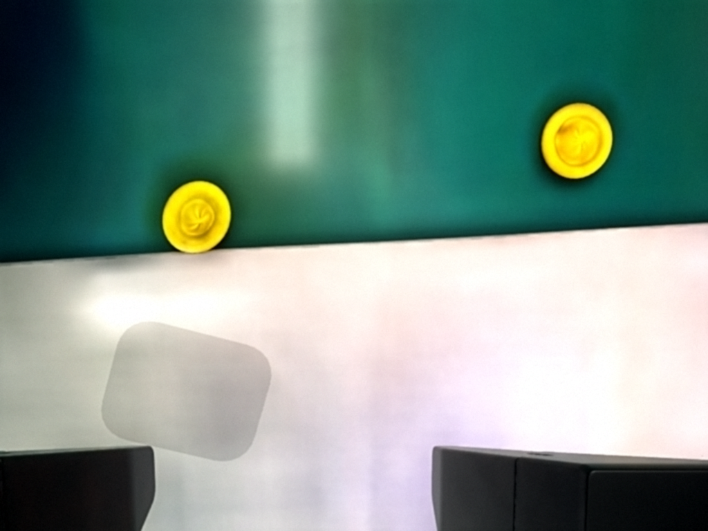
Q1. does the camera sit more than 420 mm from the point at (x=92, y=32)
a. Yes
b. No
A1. b

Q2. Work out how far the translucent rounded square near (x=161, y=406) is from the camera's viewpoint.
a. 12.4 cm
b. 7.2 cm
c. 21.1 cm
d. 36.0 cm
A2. c

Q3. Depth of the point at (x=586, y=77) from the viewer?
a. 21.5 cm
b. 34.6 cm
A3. a

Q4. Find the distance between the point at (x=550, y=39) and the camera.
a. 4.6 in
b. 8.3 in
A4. b

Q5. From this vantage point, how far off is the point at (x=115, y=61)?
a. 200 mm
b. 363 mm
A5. a

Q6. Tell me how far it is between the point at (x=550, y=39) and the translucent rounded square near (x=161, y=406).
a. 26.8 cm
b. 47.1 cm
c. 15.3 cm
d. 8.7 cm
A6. c

